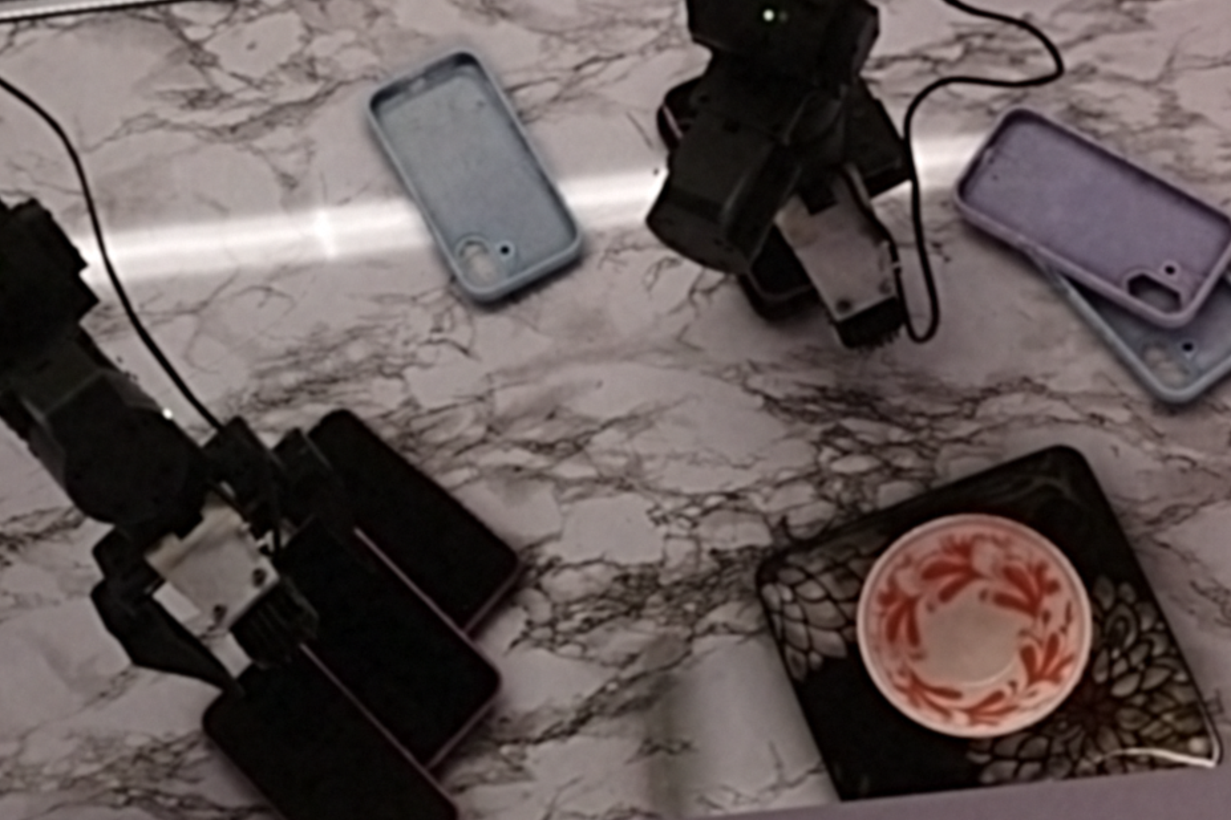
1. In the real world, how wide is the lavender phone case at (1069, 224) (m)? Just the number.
0.08
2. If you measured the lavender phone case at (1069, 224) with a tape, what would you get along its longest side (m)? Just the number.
0.15
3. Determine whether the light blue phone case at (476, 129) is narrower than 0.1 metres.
yes
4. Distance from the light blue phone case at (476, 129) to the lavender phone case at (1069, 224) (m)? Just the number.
0.35
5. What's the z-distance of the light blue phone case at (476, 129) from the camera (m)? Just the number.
1.50
